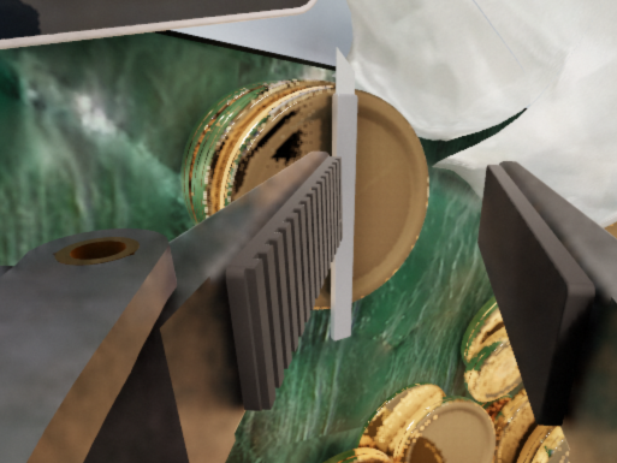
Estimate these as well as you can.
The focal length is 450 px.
pixel (568, 41) camera range (centimetres)	15.0
depth at pixel (315, 285) (centimetres)	8.4
farther target (pixel (340, 112), pixel (520, 309))	pixel (340, 112)
estimated 3D distance, pixel (520, 309) to pixel (568, 41) (centimetres)	13.4
pixel (605, 449) depth (from camera) (centimetres)	3.7
farther from camera (pixel (521, 441) vs pixel (443, 0))	pixel (521, 441)
Euclidean pixel (340, 112)–pixel (521, 441) (centimetres)	28.7
